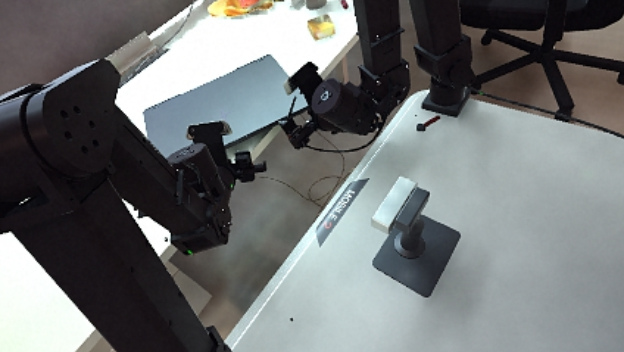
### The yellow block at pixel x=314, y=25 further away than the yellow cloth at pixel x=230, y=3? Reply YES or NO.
NO

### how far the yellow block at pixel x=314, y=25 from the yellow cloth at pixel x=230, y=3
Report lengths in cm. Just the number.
38.8

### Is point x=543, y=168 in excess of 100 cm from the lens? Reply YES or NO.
NO

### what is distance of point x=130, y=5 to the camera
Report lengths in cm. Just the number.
98.1

